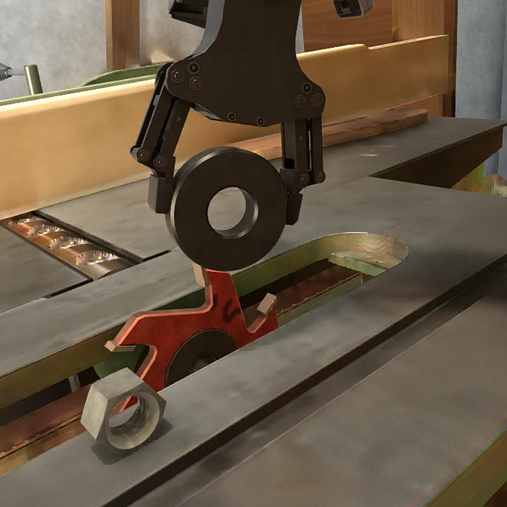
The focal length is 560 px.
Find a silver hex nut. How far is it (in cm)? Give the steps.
Pixel: (104, 405)
Edge pixels: (91, 385), (153, 439)
Size in the image = √((153 − 91)² + (439 − 385)²) = 82 px
Actual size ≈ 4.1 cm
Depth = focal length × actual size ÷ size in the image = 560 × 4.1 ÷ 82 = 28.0 cm
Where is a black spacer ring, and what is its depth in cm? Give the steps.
Pixel: (240, 255)
Edge pixels: (214, 270), (241, 148)
Size in the image = √((241 − 214)² + (270 − 148)²) = 125 px
Actual size ≈ 6.7 cm
Depth = focal length × actual size ÷ size in the image = 560 × 6.7 ÷ 125 = 30.0 cm
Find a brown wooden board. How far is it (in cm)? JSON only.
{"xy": [344, 127], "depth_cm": 88.1}
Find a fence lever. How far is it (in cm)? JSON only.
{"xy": [1, 70], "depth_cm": 95.4}
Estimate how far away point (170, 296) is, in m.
0.43
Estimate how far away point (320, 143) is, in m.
0.32
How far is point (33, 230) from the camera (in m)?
0.65
